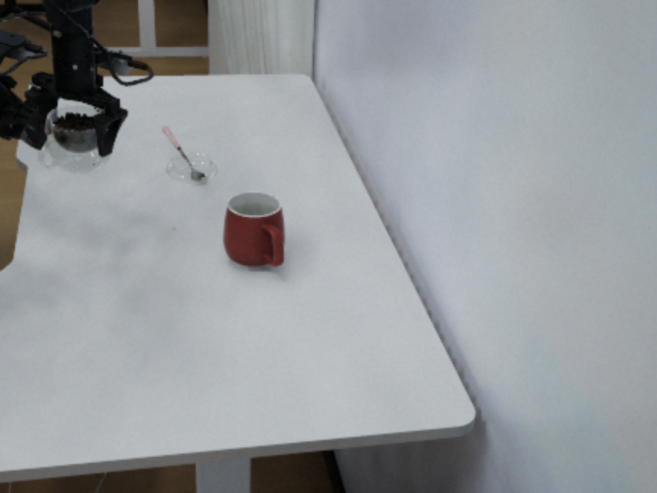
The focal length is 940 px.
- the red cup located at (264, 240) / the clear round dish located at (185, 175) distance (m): 0.3
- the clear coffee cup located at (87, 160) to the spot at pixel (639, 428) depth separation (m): 0.6
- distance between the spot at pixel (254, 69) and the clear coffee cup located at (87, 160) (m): 1.0
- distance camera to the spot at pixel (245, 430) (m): 1.1
